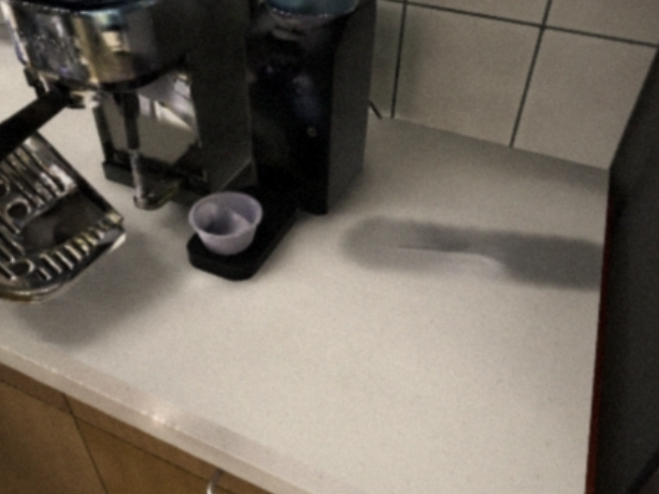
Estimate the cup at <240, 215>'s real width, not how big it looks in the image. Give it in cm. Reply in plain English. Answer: Probably around 8.2 cm.
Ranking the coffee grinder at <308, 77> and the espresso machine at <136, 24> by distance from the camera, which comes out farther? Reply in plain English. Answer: The coffee grinder, it's more distant.
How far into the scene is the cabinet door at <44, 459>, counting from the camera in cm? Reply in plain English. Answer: I'd estimate 90.0 cm.
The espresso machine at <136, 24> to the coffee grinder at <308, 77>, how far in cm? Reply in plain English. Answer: Straight line: 19.2 cm.
